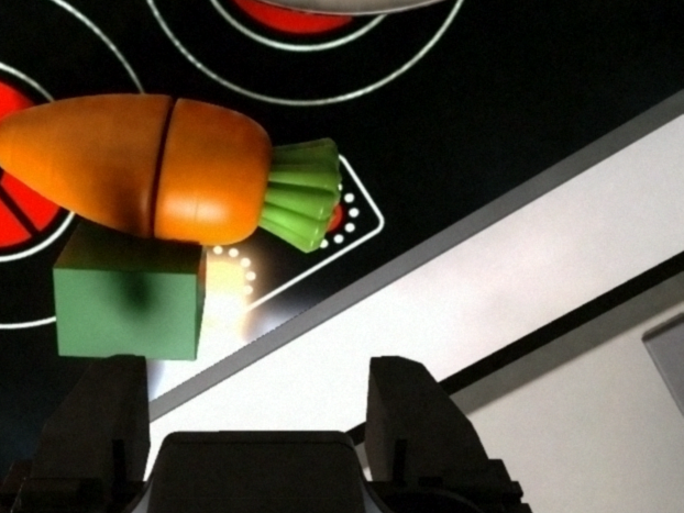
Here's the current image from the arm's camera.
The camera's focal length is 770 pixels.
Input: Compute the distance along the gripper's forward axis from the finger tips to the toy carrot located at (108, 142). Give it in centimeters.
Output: 2.8 cm ahead.
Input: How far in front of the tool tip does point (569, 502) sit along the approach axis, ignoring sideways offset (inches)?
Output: Still 7.3 in.
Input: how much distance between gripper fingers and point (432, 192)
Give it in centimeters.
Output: Distance is 8.5 cm.
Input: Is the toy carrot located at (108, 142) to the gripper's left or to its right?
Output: Left, judging by the image.
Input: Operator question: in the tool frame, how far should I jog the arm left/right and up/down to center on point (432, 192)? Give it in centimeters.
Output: You'd move 5.1 cm right and 2.9 cm up.
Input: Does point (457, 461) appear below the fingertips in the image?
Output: Yes.
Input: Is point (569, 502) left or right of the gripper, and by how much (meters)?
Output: Estimate: 0.173 m right.
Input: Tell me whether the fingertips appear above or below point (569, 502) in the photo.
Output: In the photo, the fingertips are above point (569, 502).
